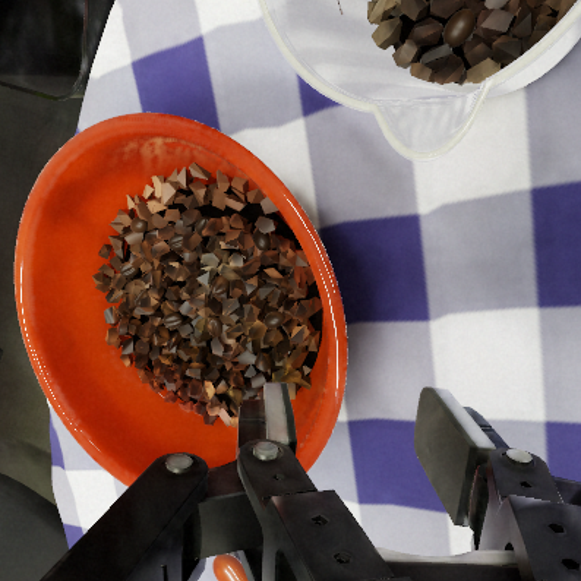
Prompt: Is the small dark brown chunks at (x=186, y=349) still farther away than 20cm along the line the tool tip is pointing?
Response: no

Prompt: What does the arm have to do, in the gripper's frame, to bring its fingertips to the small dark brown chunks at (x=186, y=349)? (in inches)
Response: Move the gripper 2.3in to the left, 0.7in down and 4.0in forward.

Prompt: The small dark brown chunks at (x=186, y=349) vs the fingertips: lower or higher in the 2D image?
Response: In the 2D image, the small dark brown chunks at (x=186, y=349) appears higher than the fingertips.

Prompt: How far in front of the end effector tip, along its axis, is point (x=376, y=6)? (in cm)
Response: Point (x=376, y=6) is 4.8cm ahead.

